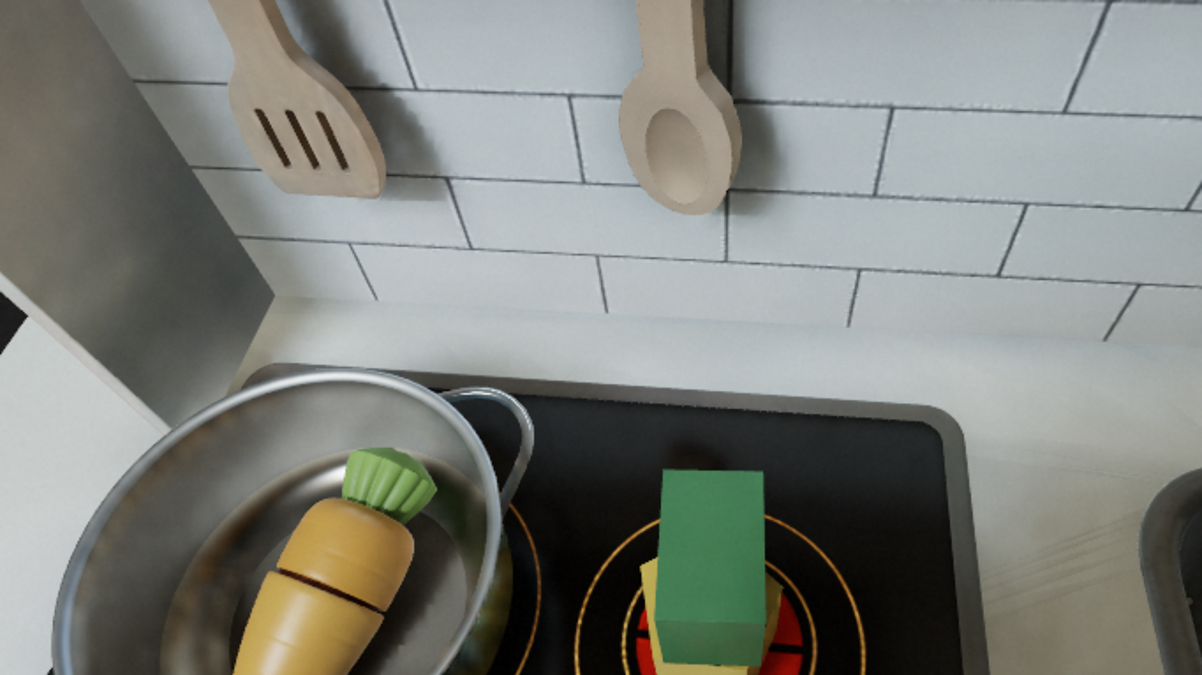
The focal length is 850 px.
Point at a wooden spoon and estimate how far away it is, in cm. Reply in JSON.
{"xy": [677, 129], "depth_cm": 24.5}
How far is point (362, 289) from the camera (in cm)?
35.7
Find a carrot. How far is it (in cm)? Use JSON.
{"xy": [304, 668], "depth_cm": 23.9}
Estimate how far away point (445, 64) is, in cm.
25.9
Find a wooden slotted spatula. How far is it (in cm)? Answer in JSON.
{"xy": [341, 150], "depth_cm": 26.6}
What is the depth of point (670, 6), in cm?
20.8
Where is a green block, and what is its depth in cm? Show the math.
Pixel: (697, 584)
Edge pixels: (709, 664), (713, 470)
Size in pixels = sqrt((713 - 709)^2 + (664 - 470)^2) = 194 px
Physical size: about 5.0 cm
Depth = focal length * physical size / size in pixels = 850 * 5.0 / 194 = 21.9 cm
